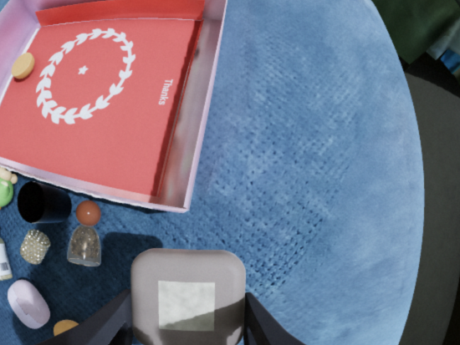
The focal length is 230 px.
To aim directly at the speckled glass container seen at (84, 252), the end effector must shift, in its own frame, down.
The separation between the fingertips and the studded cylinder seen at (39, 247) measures 16.8 cm.
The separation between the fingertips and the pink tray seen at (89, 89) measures 22.6 cm.
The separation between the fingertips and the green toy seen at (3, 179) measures 22.6 cm.
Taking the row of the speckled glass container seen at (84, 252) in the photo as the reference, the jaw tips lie below it.
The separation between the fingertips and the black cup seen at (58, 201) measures 15.0 cm.
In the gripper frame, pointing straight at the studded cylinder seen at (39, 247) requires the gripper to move down.
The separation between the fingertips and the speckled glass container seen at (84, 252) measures 11.7 cm.
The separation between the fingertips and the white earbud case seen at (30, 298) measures 19.4 cm.
